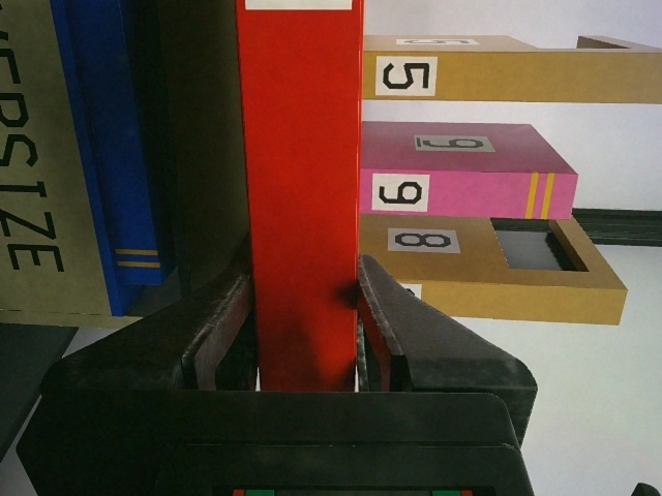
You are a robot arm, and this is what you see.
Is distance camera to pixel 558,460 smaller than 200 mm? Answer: no
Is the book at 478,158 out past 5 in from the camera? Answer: yes
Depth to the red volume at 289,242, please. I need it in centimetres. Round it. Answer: 13 cm.
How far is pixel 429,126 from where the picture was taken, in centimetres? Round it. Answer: Its depth is about 38 cm.
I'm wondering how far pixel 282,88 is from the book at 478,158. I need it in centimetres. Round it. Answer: About 22 cm.
